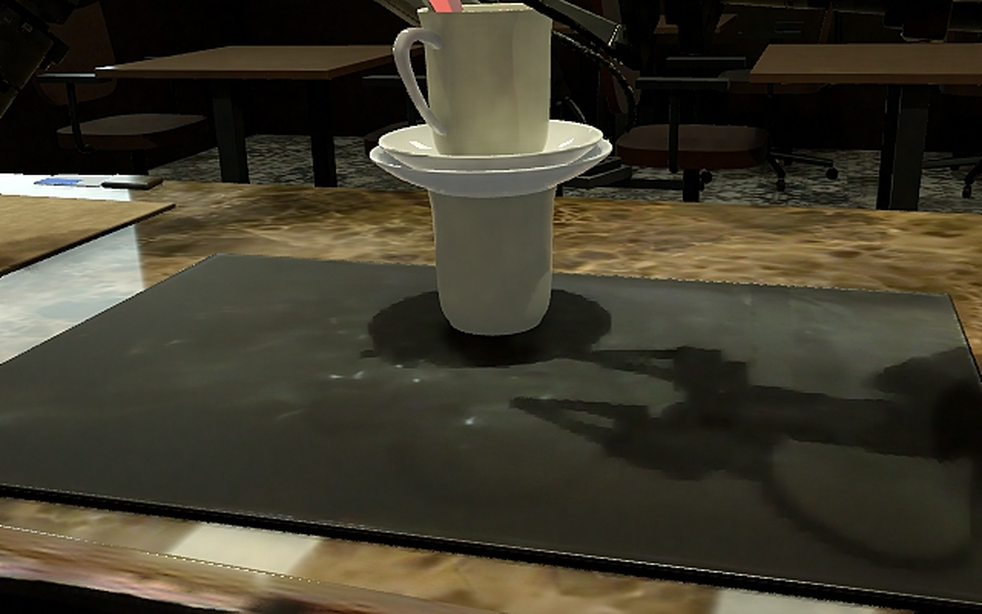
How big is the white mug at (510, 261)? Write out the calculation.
Real size ≈ 7.8 cm
Opposite edges: (436, 263), (552, 260)
Size in the image = √((552 - 436)² + (263 - 260)²) = 116 px
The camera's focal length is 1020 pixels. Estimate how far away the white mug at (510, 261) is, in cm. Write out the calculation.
Distance = focal length × real size / size in the image = 1020 × 7.8 / 116 = 68.6 cm
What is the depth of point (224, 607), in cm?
32.3
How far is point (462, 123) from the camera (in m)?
0.64
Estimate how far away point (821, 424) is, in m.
0.55
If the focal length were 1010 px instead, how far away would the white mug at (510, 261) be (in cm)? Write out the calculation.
Distance = focal length × real size / size in the image = 1010 × 7.8 / 116 = 67.9 cm
